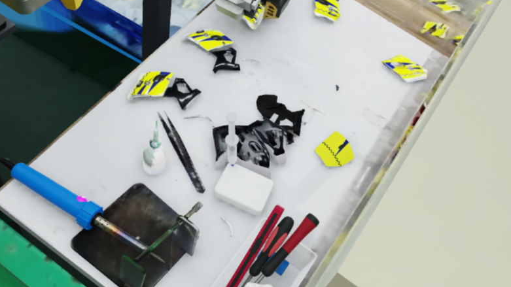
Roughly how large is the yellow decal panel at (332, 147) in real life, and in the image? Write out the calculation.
Actual span ≈ 4.5 cm
Endpoints: (325, 139), (345, 164)
Apparent span = √((345 − 325)² + (164 − 139)²) = 32 px
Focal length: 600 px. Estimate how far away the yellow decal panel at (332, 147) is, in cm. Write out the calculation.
Depth = focal length × actual span ÷ apparent span = 600 × 4.5 ÷ 32 = 84.4 cm
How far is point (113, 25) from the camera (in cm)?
148.7
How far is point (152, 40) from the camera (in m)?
1.320
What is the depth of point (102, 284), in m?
0.667
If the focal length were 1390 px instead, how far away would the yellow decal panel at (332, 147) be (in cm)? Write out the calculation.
Depth = focal length × actual span ÷ apparent span = 1390 × 4.5 ÷ 32 = 195.5 cm
